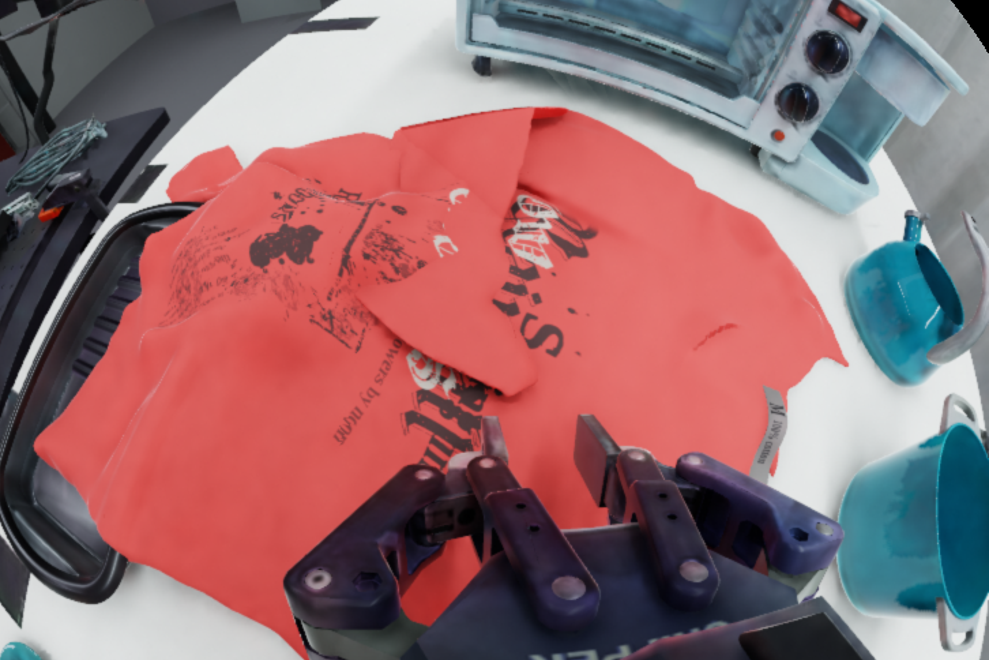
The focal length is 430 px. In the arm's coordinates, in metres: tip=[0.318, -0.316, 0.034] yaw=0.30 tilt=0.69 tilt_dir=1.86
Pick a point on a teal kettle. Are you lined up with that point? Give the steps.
Teal kettle: at (897, 302)
Going straight down, the gripper lands at: (525, 452)
Offset right in the image ≈ 0.291 m
Offset up in the image ≈ 0.081 m
Image right, in the arm's axes = (cos(yaw), sin(yaw)) = (cos(0.30), sin(0.30)) = (0.955, 0.296)
Image up, in the arm's axes = (-sin(yaw), cos(yaw)) = (-0.296, 0.955)
Move = offset right · image right + offset up · image up = 0.291 · (0.955, 0.296) + 0.081 · (-0.296, 0.955) = (0.254, 0.163) m
Target = tip + move = (0.318, -0.316) + (0.254, 0.163) = (0.572, -0.153) m
Length of the move = √(0.254² + 0.163²) = 0.302 m
Lined up (within 0.02 m)? 0.302 ≥ 0.02, so no
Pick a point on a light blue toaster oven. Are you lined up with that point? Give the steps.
Light blue toaster oven: at (650, 2)
Going straight down, the gripper lands at: (525, 452)
Offset right in the image ≈ 0.109 m
Offset up in the image ≈ 0.289 m
Image right, in the arm's axes = (cos(yaw), sin(yaw)) = (cos(0.30), sin(0.30)) = (0.955, 0.296)
Image up, in the arm's axes = (-sin(yaw), cos(yaw)) = (-0.296, 0.955)
Move = offset right · image right + offset up · image up = 0.109 · (0.955, 0.296) + 0.289 · (-0.296, 0.955) = (0.019, 0.308) m
Target = tip + move = (0.318, -0.316) + (0.019, 0.308) = (0.337, -0.008) m
Length of the move = √(0.019² + 0.308²) = 0.309 m
Lined up (within 0.02 m)? 0.309 ≥ 0.02, so no
